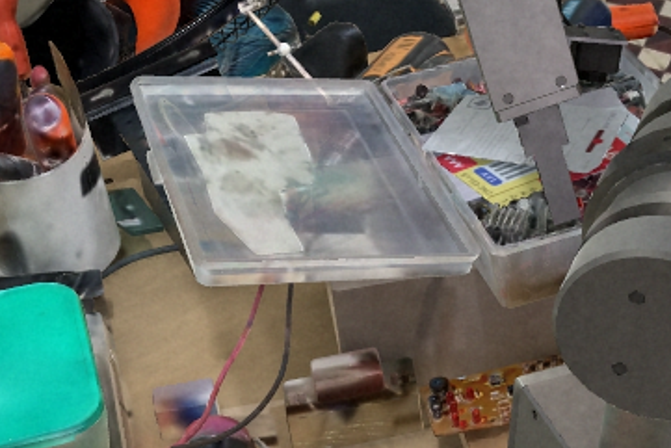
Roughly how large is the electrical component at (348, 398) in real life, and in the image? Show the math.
Actual span ≈ 8.3 cm
Edge pixels: (286, 411), (416, 385)
Span in the image = √((416 - 286)² + (411 - 385)²) = 133 px
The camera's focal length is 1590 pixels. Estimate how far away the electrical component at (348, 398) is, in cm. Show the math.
Distance = focal length · actual span / span in the image = 1590 · 8.3 / 133 = 99.2 cm
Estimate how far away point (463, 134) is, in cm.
102.3
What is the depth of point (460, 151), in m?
1.007
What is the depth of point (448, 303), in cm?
100.2
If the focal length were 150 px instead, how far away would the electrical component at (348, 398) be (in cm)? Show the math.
Distance = focal length · actual span / span in the image = 150 · 8.3 / 133 = 9.4 cm
